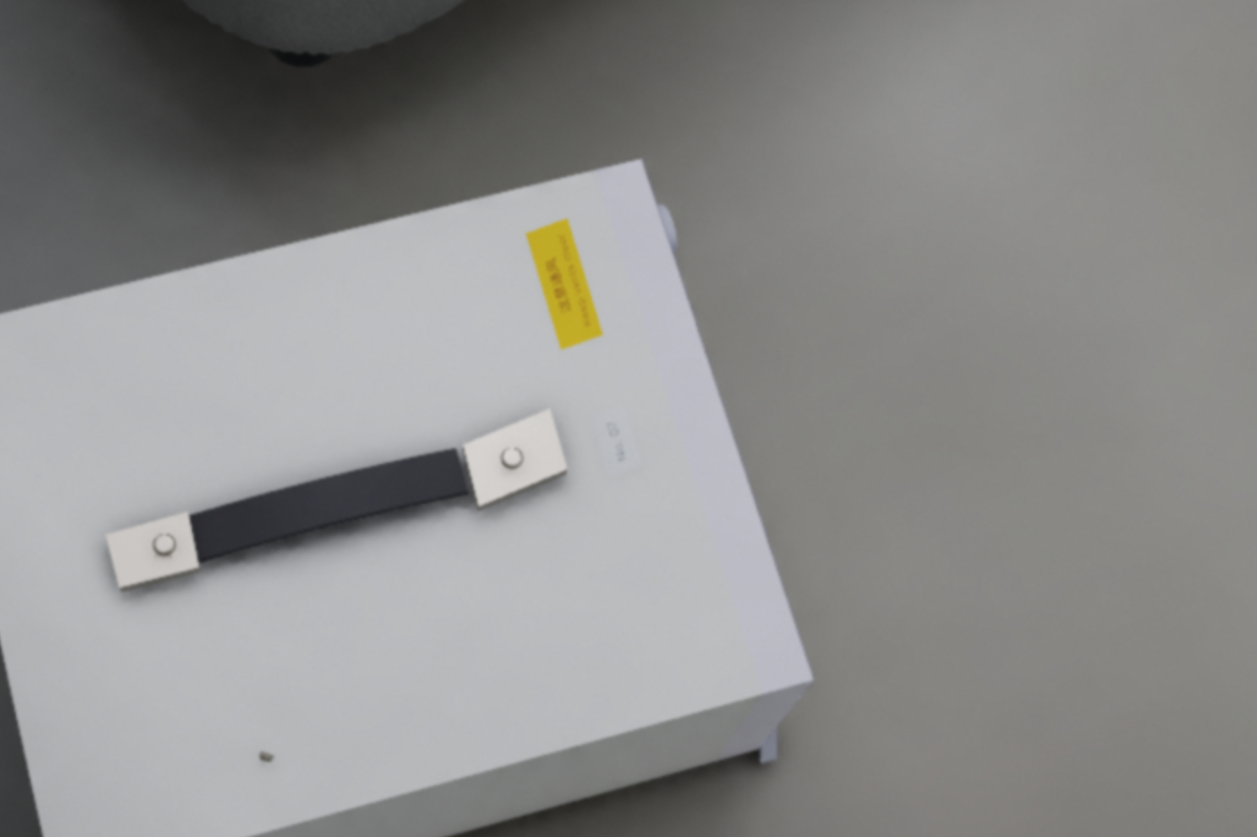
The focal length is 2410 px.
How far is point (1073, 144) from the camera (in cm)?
128.4
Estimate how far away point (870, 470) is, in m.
1.21
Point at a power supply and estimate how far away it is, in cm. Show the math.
Pixel: (542, 590)
Endpoints: (302, 240), (447, 836)
Size in pixels = √((447 − 302)² + (836 − 240)²) = 613 px
True size ≈ 27.2 cm
Depth = focal length × true size ÷ size in pixels = 2410 × 27.2 ÷ 613 = 106.9 cm
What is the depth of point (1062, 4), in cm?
131.3
